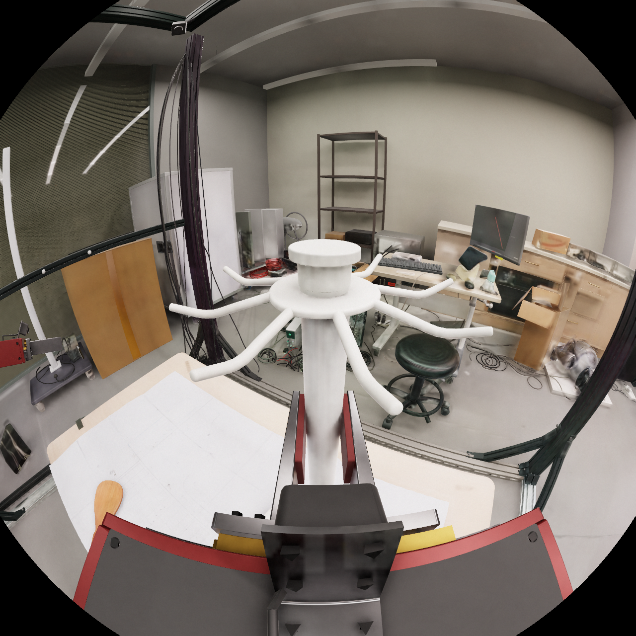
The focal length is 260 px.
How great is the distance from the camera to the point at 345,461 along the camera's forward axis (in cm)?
10.3

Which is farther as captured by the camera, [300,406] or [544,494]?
[544,494]

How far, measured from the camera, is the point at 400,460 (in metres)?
0.472

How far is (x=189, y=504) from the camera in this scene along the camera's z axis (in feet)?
1.153

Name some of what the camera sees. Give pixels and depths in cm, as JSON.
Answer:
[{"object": "black stool", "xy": [431, 349], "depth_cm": 110.7}, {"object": "white hook stand", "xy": [324, 280], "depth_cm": 8.2}]

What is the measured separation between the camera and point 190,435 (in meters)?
0.498

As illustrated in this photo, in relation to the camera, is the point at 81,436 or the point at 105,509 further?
the point at 81,436

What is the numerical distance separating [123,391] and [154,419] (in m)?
0.214

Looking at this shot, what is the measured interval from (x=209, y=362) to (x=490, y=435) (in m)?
1.816

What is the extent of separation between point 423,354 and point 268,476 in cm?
87.8

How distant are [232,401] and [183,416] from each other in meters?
0.137

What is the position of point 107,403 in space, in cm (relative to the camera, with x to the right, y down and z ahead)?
(-63.3, 25.6, 56.2)

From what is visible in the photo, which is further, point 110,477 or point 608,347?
point 608,347

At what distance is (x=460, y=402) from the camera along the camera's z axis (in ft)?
4.451

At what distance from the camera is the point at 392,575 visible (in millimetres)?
45

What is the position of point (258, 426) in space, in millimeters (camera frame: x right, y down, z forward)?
(-135, 245, 537)

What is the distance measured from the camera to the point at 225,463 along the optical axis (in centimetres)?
44.5

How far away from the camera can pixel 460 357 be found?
5.319ft
